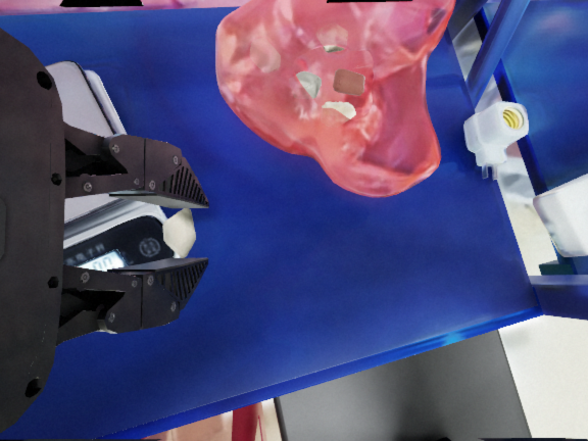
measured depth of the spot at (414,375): 66 centimetres
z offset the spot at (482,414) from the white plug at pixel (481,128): 35 centimetres
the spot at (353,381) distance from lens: 63 centimetres
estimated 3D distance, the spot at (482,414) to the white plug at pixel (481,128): 70 centimetres
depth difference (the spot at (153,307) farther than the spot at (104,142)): 3 centimetres
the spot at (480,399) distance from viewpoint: 67 centimetres
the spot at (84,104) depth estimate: 23 centimetres
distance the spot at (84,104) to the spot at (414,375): 76 centimetres
